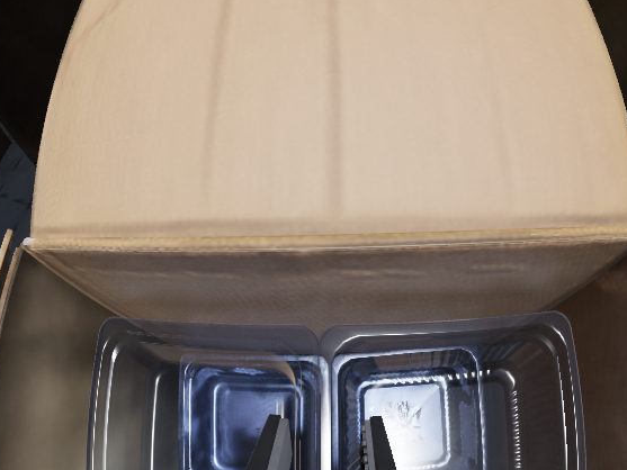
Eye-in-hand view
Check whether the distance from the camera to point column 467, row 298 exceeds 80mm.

yes

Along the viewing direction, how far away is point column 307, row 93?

The depth of point column 307, row 93 is 102mm.

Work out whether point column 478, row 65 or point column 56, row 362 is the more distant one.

Comparing how far point column 478, row 65 and point column 56, row 362 are from the camera, the farther is point column 56, row 362.

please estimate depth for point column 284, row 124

The scene depth at point column 284, row 124 is 102mm.

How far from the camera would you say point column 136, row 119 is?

Point column 136, row 119 appears at a camera distance of 105mm.

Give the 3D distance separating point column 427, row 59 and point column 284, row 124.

The real-world distance between point column 427, row 59 and point column 284, row 124 is approximately 51mm.

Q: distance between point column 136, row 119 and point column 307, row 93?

As the crow flies, point column 136, row 119 to point column 307, row 93 is 59mm.

